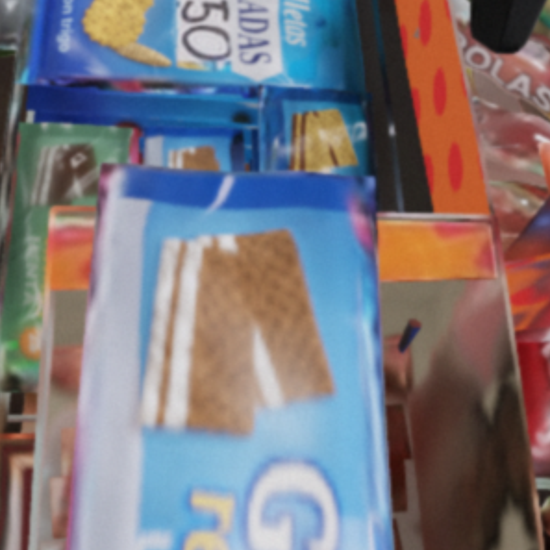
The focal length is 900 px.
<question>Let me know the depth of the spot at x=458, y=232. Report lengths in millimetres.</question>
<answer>218 millimetres</answer>
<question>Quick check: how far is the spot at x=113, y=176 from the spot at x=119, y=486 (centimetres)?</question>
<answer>4.7 centimetres</answer>
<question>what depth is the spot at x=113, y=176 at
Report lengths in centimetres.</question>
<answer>12.8 centimetres</answer>
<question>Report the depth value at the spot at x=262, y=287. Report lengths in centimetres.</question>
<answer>11.3 centimetres</answer>
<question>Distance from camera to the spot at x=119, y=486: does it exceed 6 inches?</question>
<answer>no</answer>
